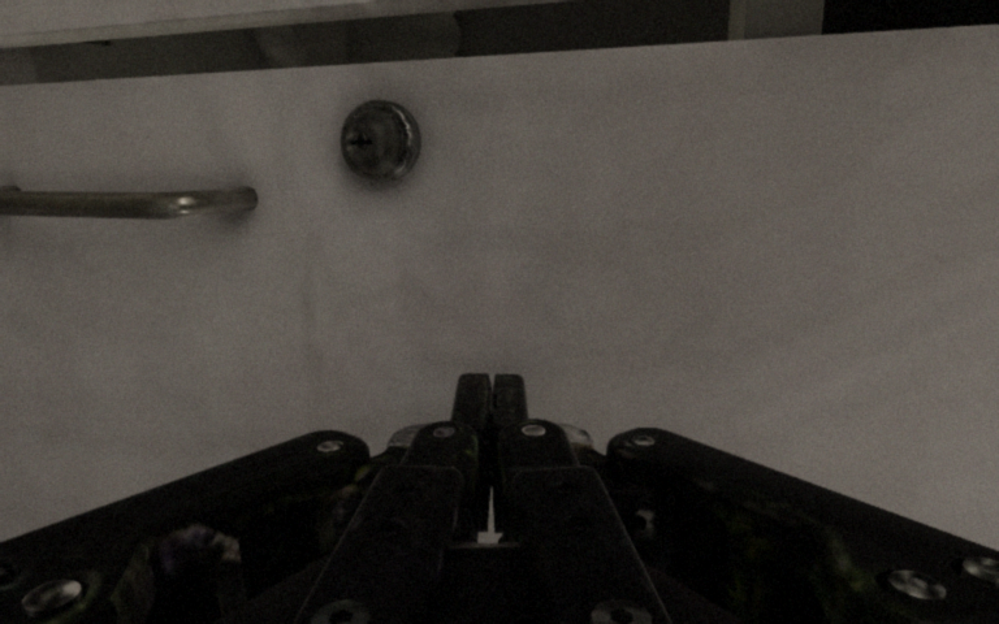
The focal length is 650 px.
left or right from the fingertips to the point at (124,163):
Left
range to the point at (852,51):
15 centimeters
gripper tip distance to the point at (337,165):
9 centimeters
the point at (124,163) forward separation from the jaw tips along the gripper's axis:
8 centimeters
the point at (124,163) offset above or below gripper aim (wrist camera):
6 centimeters up
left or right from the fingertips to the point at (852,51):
Right
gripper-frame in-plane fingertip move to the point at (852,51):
8 centimeters right; 8 centimeters up
